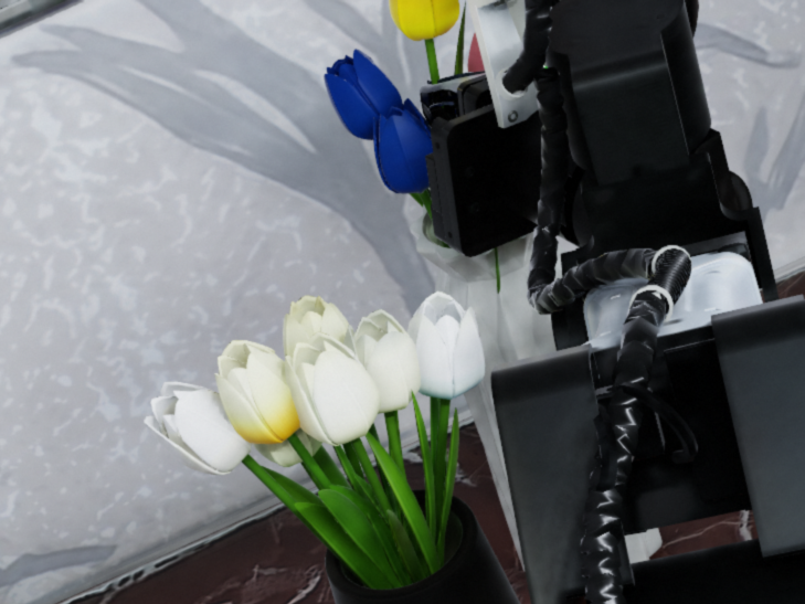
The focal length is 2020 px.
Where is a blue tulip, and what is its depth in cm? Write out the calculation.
Pixel: (364, 99)
Endpoints: (336, 115), (384, 73)
Size in the image = √((384 − 336)² + (115 − 73)²) = 64 px
Real size ≈ 3.1 cm
Depth = focal length × real size ÷ size in the image = 2020 × 3.1 ÷ 64 = 97.8 cm
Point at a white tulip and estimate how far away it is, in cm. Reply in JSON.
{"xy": [193, 431], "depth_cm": 82.0}
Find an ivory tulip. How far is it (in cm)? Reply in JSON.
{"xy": [336, 396], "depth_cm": 80.6}
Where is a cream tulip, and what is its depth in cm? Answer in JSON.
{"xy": [241, 390], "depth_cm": 81.1}
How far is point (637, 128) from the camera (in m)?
0.777
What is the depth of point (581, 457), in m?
0.564
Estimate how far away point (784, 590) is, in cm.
54.1
